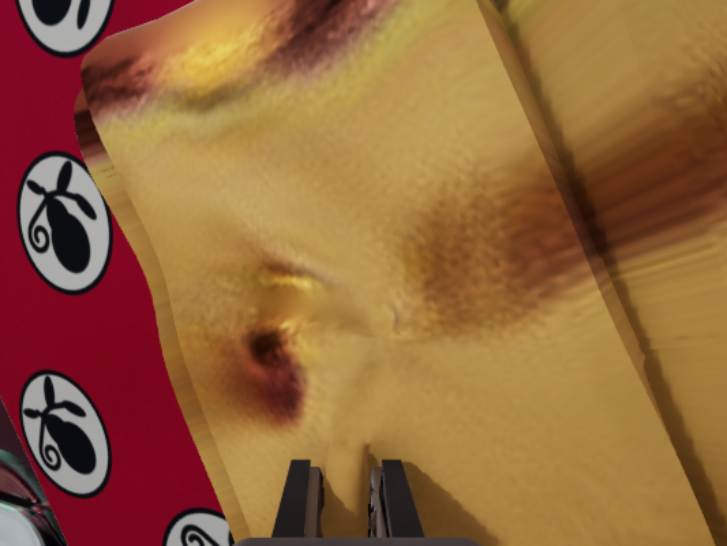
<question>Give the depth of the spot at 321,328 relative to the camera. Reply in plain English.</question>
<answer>Along the camera's viewing axis, the spot at 321,328 is 15.1 centimeters out.</answer>
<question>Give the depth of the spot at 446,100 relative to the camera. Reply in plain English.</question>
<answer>Along the camera's viewing axis, the spot at 446,100 is 12.7 centimeters out.</answer>
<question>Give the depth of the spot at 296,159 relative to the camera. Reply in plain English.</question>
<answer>Along the camera's viewing axis, the spot at 296,159 is 14.8 centimeters out.</answer>
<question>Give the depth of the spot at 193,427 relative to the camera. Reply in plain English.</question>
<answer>Along the camera's viewing axis, the spot at 193,427 is 19.5 centimeters out.</answer>
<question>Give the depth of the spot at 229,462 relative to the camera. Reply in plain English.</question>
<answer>Along the camera's viewing axis, the spot at 229,462 is 17.2 centimeters out.</answer>
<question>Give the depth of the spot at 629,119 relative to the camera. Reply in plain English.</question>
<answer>Along the camera's viewing axis, the spot at 629,119 is 12.9 centimeters out.</answer>
